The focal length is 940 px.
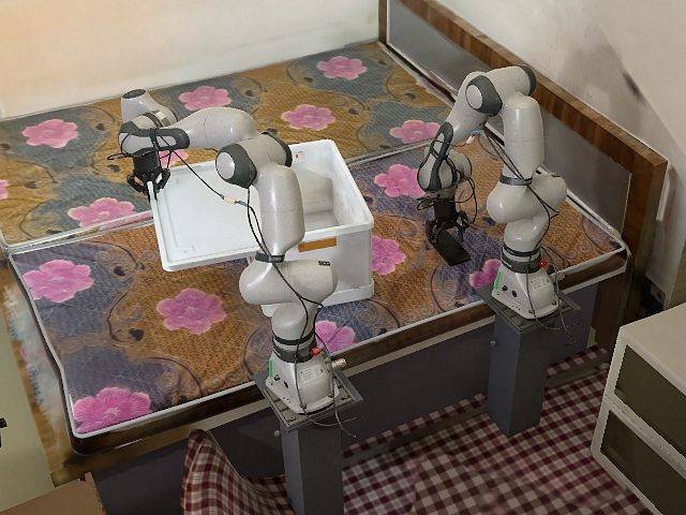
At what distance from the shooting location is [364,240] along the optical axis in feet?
9.250

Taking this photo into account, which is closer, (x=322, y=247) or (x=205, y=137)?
(x=205, y=137)

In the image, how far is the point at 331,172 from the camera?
323.1 centimetres

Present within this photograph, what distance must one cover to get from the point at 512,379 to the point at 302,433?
77.5cm

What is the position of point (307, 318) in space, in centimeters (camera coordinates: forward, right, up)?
(242.0, -9.3, -15.6)

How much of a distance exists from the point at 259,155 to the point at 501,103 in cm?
70.3

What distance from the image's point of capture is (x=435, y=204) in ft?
10.074

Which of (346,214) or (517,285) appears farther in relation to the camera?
(346,214)

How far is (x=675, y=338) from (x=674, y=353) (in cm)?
6.8

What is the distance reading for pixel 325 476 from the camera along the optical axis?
109.86 inches

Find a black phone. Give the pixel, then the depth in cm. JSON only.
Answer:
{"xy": [456, 249], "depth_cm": 313.5}

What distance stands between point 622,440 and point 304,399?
42.31 inches

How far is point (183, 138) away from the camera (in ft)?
8.138

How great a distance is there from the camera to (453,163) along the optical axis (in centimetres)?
292.8

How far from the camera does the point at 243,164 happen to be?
7.674ft

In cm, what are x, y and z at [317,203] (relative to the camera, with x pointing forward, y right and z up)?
(330.3, -8.9, 19.1)

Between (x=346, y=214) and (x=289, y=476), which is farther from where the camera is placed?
(x=346, y=214)

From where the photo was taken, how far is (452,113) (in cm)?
279.6
